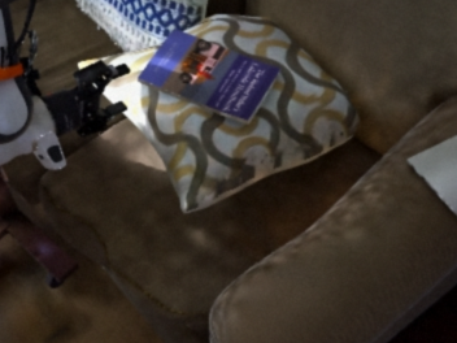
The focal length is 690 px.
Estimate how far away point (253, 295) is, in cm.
104.2
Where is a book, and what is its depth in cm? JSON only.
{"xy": [191, 74], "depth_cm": 133.1}
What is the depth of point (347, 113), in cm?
135.6
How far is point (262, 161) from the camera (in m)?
1.286
